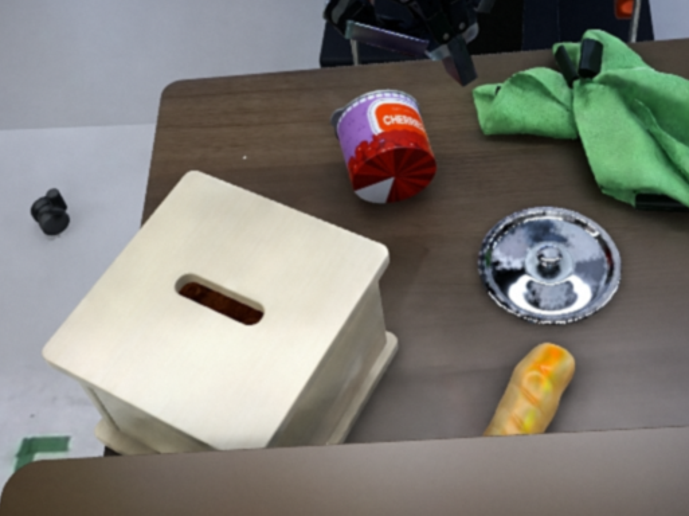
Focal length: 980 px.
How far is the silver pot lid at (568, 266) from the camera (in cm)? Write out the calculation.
Actual span: about 9.8 cm
Opposite edges: (478, 266), (621, 266)
Span in the image = 621 - 478 = 143 px
Depth = focal length * actual span / span in the image = 980 * 9.8 / 143 = 67.2 cm
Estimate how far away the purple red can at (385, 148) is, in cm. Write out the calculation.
Actual span: about 8.1 cm
Opposite edges: (368, 97), (402, 199)
Span in the image = sqrt((402 - 368)^2 + (199 - 97)^2) = 108 px
Depth = focal length * actual span / span in the image = 980 * 8.1 / 108 = 73.5 cm
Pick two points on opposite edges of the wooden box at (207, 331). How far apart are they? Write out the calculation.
Actual span: about 18.6 cm
Opposite edges: (94, 286), (369, 396)
Span in the image = sqrt((369 - 94)^2 + (396 - 286)^2) = 296 px
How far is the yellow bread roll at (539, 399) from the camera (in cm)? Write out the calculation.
Actual span: about 3.3 cm
Opposite edges: (507, 384), (557, 408)
Span in the image = sqrt((557 - 507)^2 + (408 - 384)^2) = 55 px
Depth = focal length * actual span / span in the image = 980 * 3.3 / 55 = 58.8 cm
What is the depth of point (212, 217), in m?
0.60
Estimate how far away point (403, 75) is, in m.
0.81
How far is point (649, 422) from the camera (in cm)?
60.6
